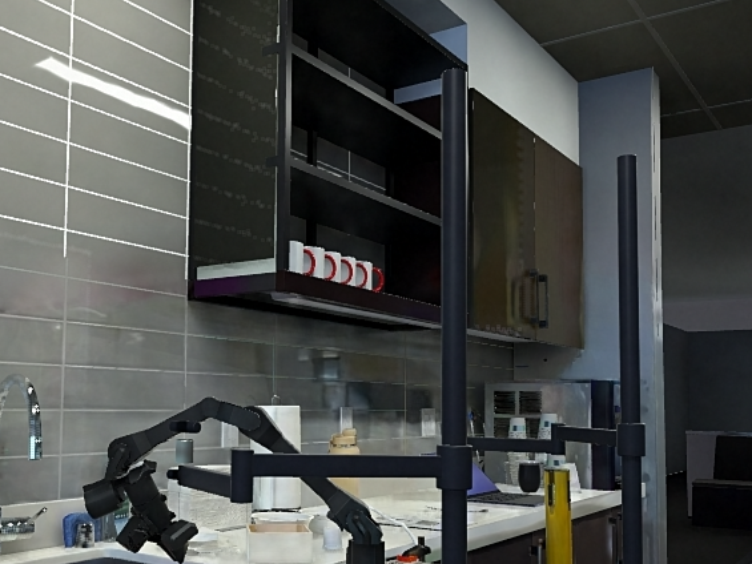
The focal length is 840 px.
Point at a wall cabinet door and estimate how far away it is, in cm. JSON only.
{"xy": [499, 302], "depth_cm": 312.7}
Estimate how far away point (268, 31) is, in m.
2.163
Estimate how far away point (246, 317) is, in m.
2.480
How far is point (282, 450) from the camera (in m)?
1.574
